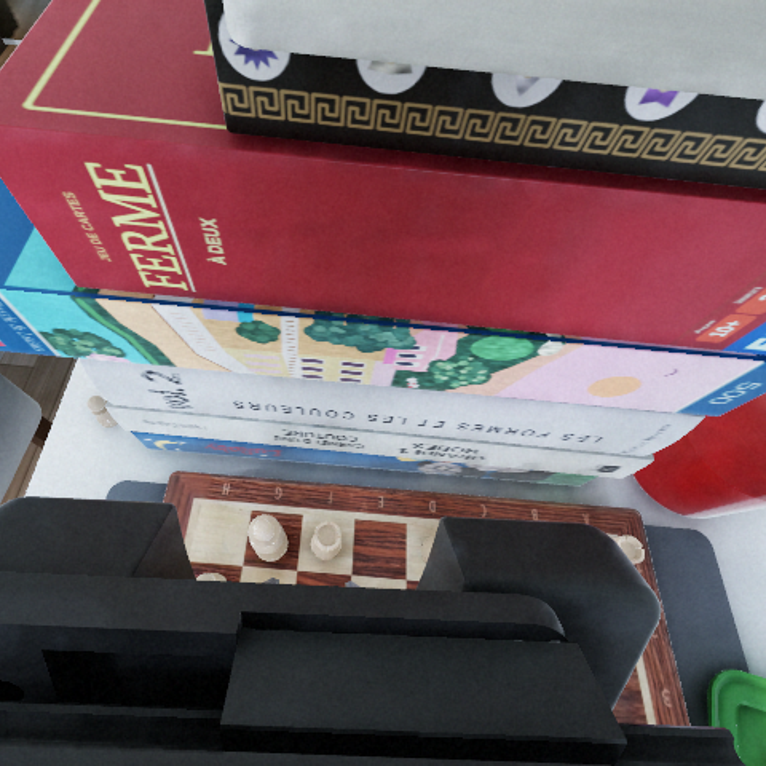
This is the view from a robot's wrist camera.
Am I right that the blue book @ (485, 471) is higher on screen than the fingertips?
Yes
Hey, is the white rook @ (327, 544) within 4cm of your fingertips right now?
No
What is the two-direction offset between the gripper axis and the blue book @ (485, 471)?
10.5cm to the right / 5.0cm down
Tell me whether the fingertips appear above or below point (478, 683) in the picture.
Above
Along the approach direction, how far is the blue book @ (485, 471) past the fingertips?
13.5cm
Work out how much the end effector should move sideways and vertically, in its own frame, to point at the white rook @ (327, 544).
0.4cm to the right / 4.2cm down
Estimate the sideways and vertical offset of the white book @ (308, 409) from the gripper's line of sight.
0.6cm to the left / 1.7cm up
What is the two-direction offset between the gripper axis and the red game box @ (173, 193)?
3.7cm to the left / 12.2cm up
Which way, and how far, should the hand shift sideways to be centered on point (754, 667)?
25.3cm to the right
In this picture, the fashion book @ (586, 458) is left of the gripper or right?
Right
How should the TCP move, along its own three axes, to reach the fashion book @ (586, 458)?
14.9cm to the right / 2.0cm down / 10.6cm forward
